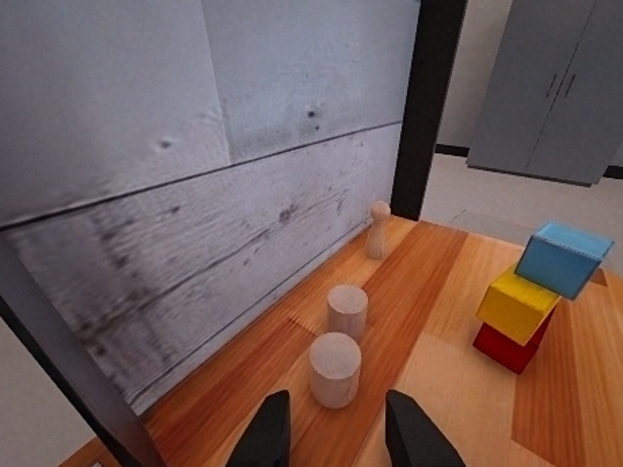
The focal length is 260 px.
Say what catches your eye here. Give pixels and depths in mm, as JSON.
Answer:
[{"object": "yellow block", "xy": [520, 321], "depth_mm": 139}, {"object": "blue cube", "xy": [555, 269], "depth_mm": 135}, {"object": "wooden cylinder", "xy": [338, 348], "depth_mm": 147}, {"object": "wooden pin", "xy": [380, 209], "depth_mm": 241}, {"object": "red arch block", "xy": [511, 352], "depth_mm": 156}]

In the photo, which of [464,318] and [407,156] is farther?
[407,156]

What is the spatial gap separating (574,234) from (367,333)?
0.462 ft

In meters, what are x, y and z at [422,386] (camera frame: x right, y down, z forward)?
(0.070, 0.096, 0.155)

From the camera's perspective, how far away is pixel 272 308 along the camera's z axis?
0.213m

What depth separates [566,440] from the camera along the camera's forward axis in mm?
128

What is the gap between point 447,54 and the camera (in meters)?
0.246

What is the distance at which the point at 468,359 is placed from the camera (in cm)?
16.9

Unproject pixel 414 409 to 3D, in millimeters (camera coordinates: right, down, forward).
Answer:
(43, 73, 103)

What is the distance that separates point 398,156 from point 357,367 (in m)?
0.261

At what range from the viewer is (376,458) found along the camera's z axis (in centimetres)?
12.6

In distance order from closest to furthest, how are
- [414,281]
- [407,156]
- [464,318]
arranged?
[464,318] → [414,281] → [407,156]

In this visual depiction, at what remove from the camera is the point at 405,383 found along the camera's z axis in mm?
157

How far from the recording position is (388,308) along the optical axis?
209 millimetres

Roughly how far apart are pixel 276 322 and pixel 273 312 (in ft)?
0.034

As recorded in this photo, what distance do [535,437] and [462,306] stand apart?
0.092 metres

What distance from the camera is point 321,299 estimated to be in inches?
8.70

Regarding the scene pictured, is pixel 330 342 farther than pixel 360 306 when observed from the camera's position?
No
